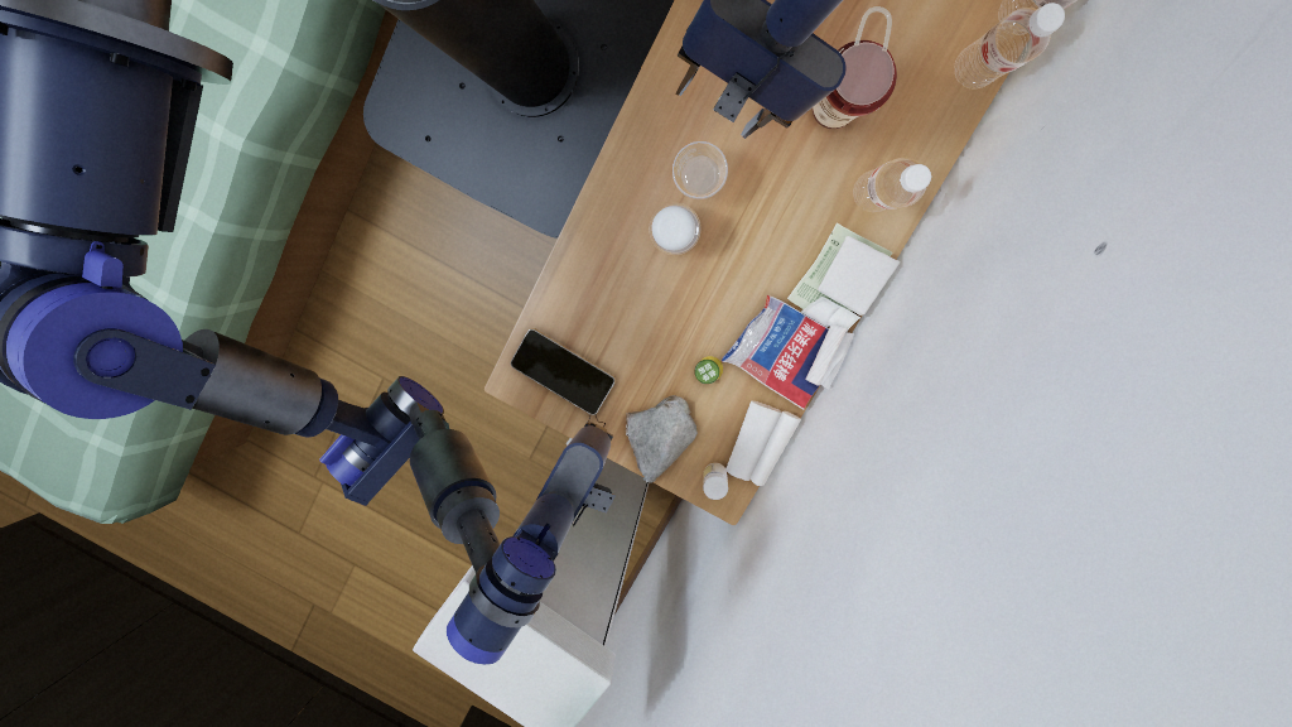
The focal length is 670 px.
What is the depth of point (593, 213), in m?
1.048
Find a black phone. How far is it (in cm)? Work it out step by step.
Pixel: (535, 364)
Endpoints: (518, 347), (605, 399)
Size in pixels = sqrt((605 - 518)^2 + (399 - 347)^2) = 101 px
Actual size: about 16.4 cm
Depth = focal length * actual size / size in pixels = 670 * 16.4 / 101 = 108.8 cm
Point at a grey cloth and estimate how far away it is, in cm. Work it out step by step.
Pixel: (646, 433)
Endpoints: (633, 450), (696, 425)
Size in pixels = sqrt((696 - 633)^2 + (450 - 425)^2) = 68 px
Actual size: about 11.0 cm
Depth = focal length * actual size / size in pixels = 670 * 11.0 / 68 = 108.4 cm
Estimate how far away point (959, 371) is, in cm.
64.0
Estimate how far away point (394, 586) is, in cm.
202.9
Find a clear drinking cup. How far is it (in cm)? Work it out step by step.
Pixel: (697, 182)
Endpoints: (700, 141), (700, 199)
Size in pixels = 199 - 141 = 58 px
Actual size: about 8.3 cm
Depth = focal length * actual size / size in pixels = 670 * 8.3 / 58 = 95.9 cm
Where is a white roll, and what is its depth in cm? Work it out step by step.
Pixel: (784, 436)
Endpoints: (757, 485), (792, 414)
Size in pixels = sqrt((792 - 757)^2 + (485 - 414)^2) = 79 px
Actual size: about 12.5 cm
Depth = focal length * actual size / size in pixels = 670 * 12.5 / 79 = 106.0 cm
